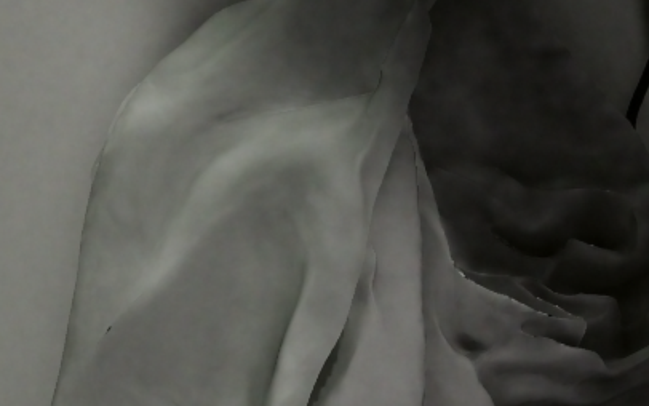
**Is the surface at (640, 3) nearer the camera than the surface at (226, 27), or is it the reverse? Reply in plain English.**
In the comparison between the surface at (640, 3) and the surface at (226, 27), the closer to the camera is the surface at (226, 27).

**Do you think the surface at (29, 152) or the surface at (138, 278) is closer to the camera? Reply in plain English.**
The nearer to the camera, of the surface at (29, 152) and the surface at (138, 278), is the surface at (138, 278).

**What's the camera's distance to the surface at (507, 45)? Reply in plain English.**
The camera sees the surface at (507, 45) at a depth of 0.215 m.

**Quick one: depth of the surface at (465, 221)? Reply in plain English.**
The z-distance from the camera to the surface at (465, 221) is 0.207 m.

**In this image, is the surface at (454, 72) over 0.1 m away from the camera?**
Yes

